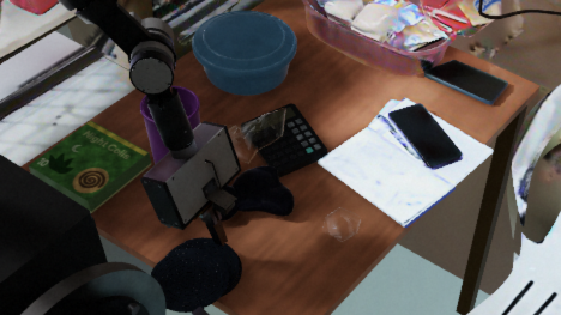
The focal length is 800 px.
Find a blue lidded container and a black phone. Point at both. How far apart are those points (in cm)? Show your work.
Blue lidded container: pixel (257, 59), depth ≈ 146.4 cm
Black phone: pixel (471, 85), depth ≈ 157.4 cm
Offset across the image ≈ 40.3 cm
Depth offset = 157.4 - 146.4 = 11.0 cm
Distance = √(offset across the image² + depth offset²) = √(40.3² + 11.0²) = 41.8 cm
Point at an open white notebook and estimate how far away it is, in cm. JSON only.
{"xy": [372, 156], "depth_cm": 143.0}
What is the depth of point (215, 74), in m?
1.489
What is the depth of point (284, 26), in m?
1.546
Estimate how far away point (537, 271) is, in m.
1.665
